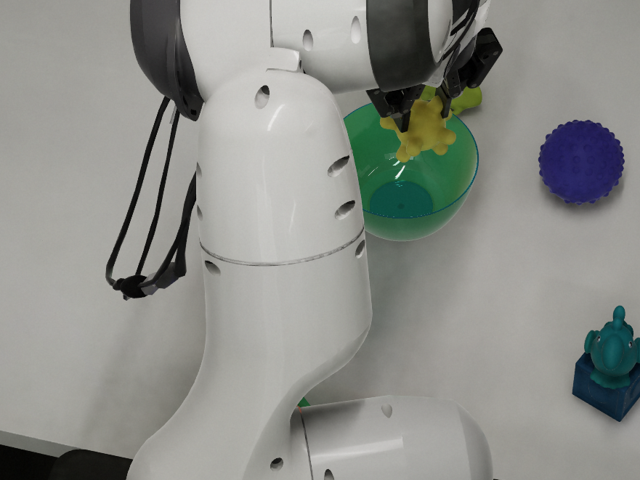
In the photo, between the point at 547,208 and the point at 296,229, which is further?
the point at 547,208

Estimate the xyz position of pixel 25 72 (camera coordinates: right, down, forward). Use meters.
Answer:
(-0.312, -0.177, 2.504)

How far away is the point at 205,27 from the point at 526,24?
3.351 feet

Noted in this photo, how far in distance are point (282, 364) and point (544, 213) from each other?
0.871m

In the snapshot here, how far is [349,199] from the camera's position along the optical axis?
1536mm

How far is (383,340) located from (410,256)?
10.4 cm

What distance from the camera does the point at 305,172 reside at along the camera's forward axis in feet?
4.946

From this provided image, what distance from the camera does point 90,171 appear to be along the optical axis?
2.423 m

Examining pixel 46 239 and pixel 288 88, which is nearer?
pixel 288 88

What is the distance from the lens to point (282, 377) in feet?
5.100

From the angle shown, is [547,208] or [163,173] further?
[547,208]

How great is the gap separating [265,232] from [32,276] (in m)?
0.870

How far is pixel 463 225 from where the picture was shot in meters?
2.372

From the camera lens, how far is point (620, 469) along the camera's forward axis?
2.201m

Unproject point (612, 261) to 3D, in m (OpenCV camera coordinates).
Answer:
(0.289, 0.021, 2.342)

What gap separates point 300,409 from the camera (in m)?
1.648

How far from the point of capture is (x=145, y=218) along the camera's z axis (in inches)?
93.94
